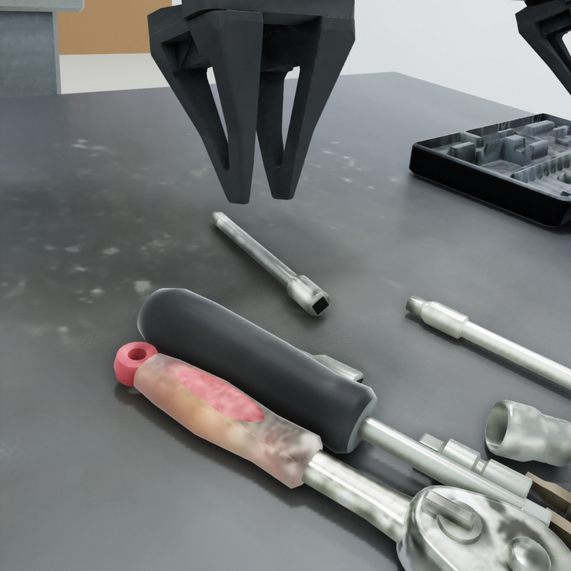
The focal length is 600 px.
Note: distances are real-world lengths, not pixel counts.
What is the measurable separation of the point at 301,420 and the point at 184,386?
0.122ft

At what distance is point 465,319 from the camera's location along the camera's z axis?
0.816 feet

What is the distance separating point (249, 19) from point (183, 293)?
103mm

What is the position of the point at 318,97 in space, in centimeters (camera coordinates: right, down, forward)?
(1.4, -8.0, 25.9)

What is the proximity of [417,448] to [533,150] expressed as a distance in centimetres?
35.7

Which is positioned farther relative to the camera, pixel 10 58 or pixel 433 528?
pixel 10 58

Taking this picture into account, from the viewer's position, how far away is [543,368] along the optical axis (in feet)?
0.759

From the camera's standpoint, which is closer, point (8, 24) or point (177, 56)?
point (177, 56)

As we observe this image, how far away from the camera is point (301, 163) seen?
27.2cm

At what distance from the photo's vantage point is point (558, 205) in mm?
365

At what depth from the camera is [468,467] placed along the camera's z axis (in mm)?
176

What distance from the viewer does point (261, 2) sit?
228 millimetres

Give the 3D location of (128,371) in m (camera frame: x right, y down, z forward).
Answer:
(-0.050, 0.027, 0.192)

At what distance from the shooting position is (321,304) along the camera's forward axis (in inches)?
9.88

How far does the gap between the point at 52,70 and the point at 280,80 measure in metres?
0.463

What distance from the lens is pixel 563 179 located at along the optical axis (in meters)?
0.434

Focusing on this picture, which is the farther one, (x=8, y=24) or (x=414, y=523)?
(x=8, y=24)
